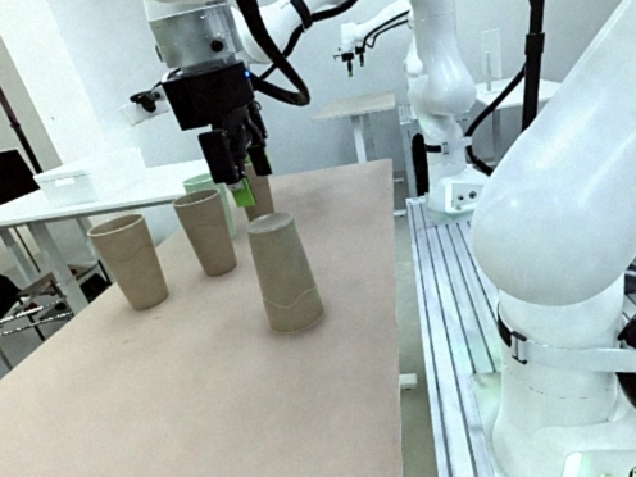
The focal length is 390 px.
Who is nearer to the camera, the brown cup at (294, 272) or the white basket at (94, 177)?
the brown cup

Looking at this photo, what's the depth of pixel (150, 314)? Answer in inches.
28.4 in

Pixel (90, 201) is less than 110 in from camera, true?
yes

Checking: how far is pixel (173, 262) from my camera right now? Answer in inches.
36.0 in

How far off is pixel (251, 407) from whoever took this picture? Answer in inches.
18.5 in

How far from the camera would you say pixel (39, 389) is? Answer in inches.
23.7 in

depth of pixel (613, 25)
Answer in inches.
9.2 in

